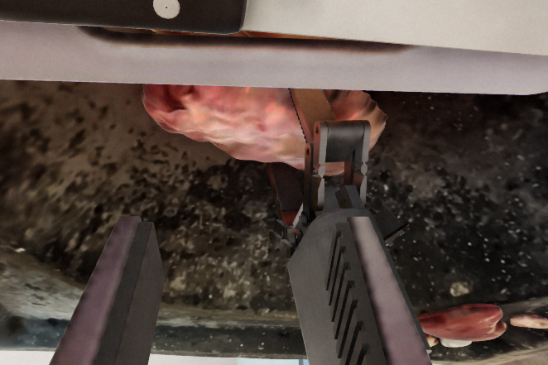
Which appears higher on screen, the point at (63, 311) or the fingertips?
In the frame, the fingertips appear higher than the point at (63, 311).
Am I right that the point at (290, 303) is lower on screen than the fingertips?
Yes.
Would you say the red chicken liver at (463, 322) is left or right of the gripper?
Right!
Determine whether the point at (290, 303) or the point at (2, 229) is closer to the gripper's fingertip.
Closest is the point at (2, 229).
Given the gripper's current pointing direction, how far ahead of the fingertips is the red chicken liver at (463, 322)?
Estimated 12.2 centimetres.
